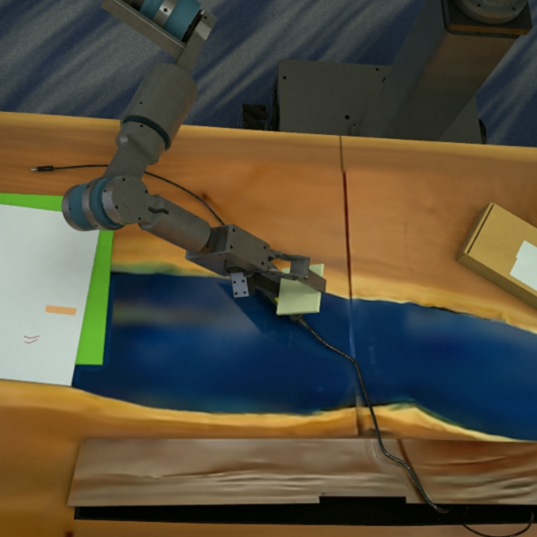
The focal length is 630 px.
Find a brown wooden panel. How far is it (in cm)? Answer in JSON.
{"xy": [125, 479], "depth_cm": 95.9}
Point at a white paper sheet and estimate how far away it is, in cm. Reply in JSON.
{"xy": [35, 341], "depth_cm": 102.5}
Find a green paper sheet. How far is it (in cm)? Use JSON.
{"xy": [88, 353], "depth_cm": 102.9}
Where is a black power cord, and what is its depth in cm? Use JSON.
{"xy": [370, 408], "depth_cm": 103.0}
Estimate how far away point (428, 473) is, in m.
1.006
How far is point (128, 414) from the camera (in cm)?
100.6
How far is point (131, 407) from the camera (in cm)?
101.0
